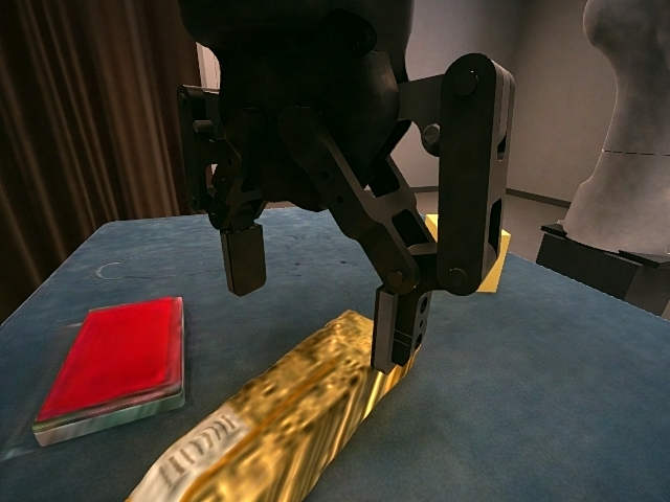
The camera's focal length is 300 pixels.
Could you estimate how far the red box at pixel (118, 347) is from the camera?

Roughly 220 mm.

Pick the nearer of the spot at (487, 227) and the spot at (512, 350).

The spot at (487, 227).

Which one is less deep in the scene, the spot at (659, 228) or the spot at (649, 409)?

The spot at (649, 409).

